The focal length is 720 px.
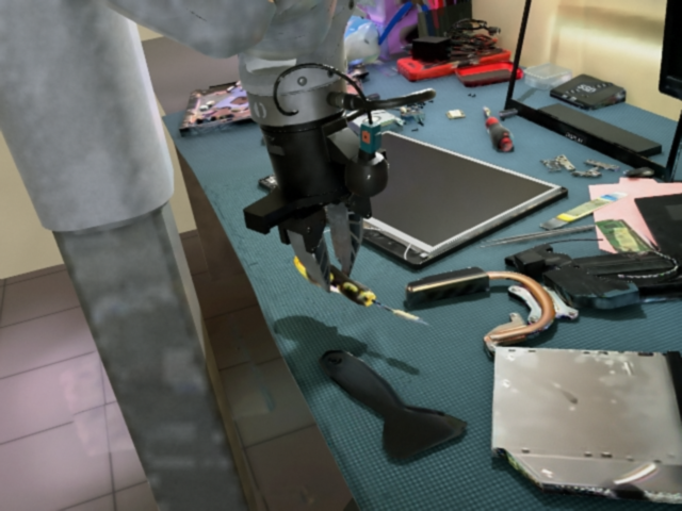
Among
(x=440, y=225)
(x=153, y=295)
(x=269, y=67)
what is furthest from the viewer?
(x=440, y=225)

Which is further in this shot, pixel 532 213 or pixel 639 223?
pixel 532 213

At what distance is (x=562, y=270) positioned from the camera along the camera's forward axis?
63.5cm

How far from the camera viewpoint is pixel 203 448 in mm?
797

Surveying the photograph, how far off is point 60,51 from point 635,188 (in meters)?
0.588

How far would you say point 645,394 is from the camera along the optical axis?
0.489 m

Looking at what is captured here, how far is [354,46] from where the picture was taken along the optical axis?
1.344m

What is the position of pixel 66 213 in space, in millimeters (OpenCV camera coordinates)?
(-241, -37, 630)

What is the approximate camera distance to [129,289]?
0.692 m

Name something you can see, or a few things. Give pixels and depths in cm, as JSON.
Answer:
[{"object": "silver optical drive", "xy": [540, 424], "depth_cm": 48.2}, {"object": "black screen panel", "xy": [438, 185], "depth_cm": 84.2}, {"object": "black plastic scraper", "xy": [359, 381], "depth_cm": 56.1}, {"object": "copper heatsink pipe", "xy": [459, 280], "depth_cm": 64.5}, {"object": "yellow black screwdriver", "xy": [337, 282], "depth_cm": 62.1}]

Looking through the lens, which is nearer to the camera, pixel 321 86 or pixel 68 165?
pixel 321 86

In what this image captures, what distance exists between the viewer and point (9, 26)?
54.0cm

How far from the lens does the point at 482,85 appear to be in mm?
1179

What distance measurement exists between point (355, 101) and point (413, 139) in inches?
19.28

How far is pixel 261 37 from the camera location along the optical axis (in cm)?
22.8

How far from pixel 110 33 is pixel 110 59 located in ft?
0.065

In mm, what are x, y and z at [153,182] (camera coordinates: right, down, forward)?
(-168, -66, 647)

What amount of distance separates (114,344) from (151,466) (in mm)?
165
